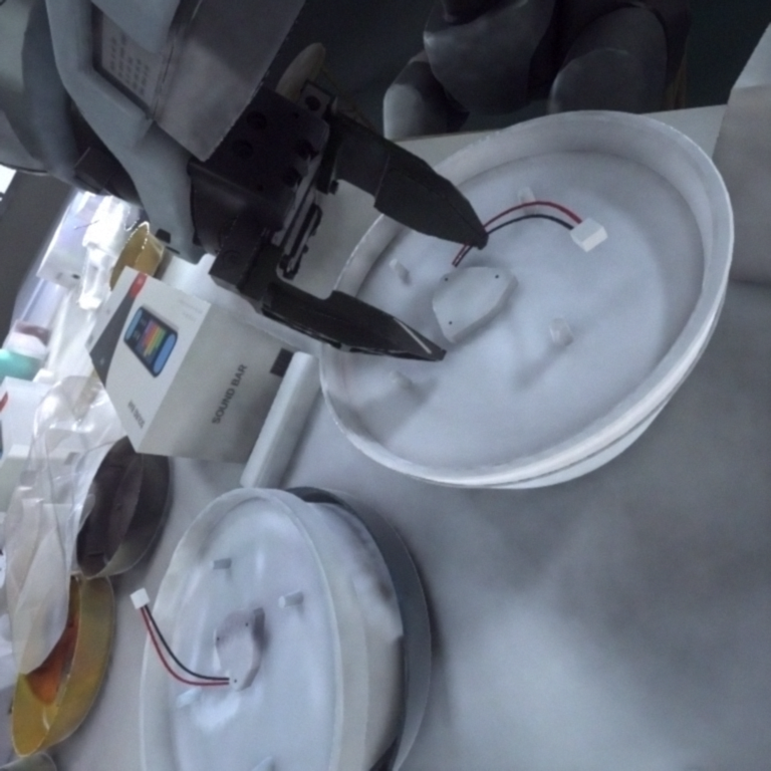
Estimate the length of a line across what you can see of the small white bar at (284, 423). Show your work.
Actual size ~ 3.4 cm
Endpoints: (267, 416), (301, 431)
Size in pixels = sqrt((301 - 267)**2 + (431 - 416)**2) = 37 px
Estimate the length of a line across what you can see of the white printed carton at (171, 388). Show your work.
Actual size ~ 13.5 cm
Endpoints: (140, 452), (213, 305)
Size in pixels = sqrt((213 - 140)**2 + (452 - 305)**2) = 164 px
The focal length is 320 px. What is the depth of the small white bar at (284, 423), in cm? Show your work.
Depth = focal length * actual size / size in pixels = 320 * 3.4 / 37 = 29.4 cm
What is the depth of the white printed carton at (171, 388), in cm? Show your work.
Depth = focal length * actual size / size in pixels = 320 * 13.5 / 164 = 26.3 cm
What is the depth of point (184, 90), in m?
0.061
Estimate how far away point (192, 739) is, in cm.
18.0
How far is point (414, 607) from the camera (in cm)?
17.6
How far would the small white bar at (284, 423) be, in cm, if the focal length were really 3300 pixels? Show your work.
Depth = focal length * actual size / size in pixels = 3300 * 3.4 / 37 = 303.2 cm
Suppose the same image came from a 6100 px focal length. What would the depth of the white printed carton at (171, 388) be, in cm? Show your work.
Depth = focal length * actual size / size in pixels = 6100 * 13.5 / 164 = 502.1 cm
